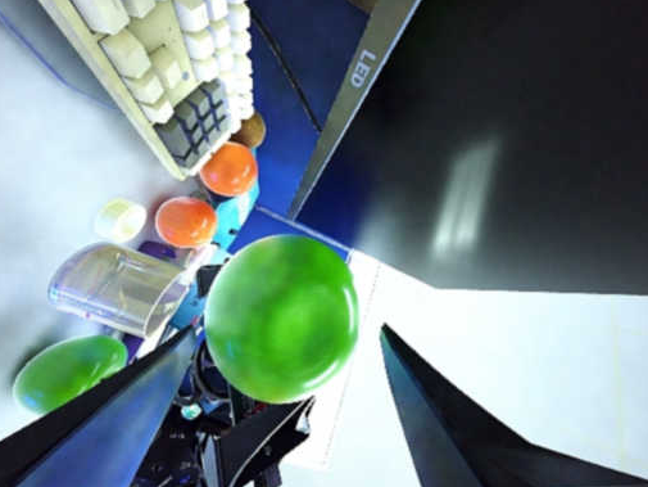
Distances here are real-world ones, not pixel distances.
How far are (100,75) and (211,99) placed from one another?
8.7 centimetres

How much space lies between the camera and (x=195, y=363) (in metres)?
0.168

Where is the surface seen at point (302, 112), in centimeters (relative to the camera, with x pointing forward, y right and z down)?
(33.2, -3.4, -20.4)

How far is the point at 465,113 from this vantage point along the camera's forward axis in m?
0.126

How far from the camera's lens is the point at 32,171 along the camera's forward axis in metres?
0.146

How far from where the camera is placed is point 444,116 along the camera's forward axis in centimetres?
13.1

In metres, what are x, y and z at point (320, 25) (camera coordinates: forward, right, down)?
(0.225, -0.004, -0.231)

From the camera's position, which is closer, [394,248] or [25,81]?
[25,81]

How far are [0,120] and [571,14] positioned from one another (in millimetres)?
282

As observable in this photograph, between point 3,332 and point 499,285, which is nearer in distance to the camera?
point 3,332

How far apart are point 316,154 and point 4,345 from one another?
0.315 metres

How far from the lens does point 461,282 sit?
1.250ft

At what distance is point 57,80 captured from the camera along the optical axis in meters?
0.137

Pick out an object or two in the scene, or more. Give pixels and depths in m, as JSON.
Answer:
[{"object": "clear cup", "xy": [127, 293], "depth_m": 0.203}, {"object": "orange red fruit", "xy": [223, 168], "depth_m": 0.267}, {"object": "transparent tape", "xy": [110, 224], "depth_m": 0.212}, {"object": "green apple", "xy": [264, 302], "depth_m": 0.078}]

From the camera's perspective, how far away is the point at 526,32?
0.291 ft

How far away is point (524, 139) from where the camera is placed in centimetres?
12.7

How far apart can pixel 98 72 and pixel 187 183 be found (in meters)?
0.236

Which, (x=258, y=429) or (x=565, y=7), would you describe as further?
(x=258, y=429)
